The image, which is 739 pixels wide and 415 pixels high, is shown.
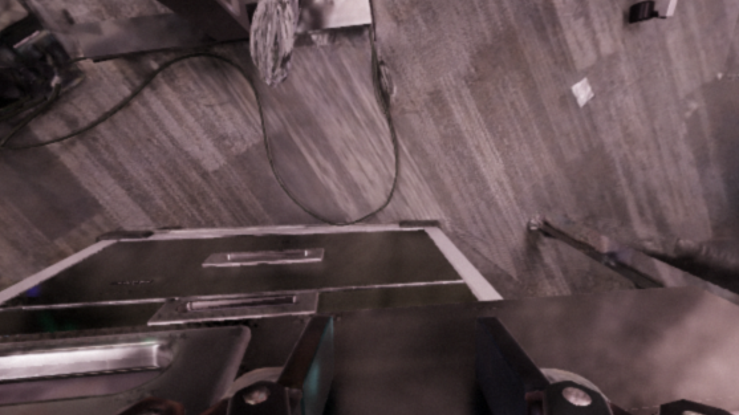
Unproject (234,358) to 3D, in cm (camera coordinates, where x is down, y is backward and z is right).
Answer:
(5.3, -11.6, -4.7)

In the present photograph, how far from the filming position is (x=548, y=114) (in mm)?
885

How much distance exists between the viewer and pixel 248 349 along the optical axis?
12.6cm

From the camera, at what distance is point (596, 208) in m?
0.973

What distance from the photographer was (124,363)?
12.6 centimetres

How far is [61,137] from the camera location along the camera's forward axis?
80.5cm

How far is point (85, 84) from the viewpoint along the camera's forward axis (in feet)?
2.559

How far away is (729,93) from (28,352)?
1467 mm

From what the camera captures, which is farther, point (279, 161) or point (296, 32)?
point (279, 161)

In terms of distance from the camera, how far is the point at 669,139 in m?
0.934

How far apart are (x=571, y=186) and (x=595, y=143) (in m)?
0.135

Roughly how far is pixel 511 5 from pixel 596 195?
59.5cm

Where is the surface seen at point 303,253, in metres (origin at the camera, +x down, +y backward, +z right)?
(0.086, -0.610, -0.121)

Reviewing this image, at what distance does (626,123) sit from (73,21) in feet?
4.621

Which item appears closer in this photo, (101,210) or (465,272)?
(465,272)

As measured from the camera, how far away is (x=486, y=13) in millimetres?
807

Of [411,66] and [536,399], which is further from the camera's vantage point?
[411,66]
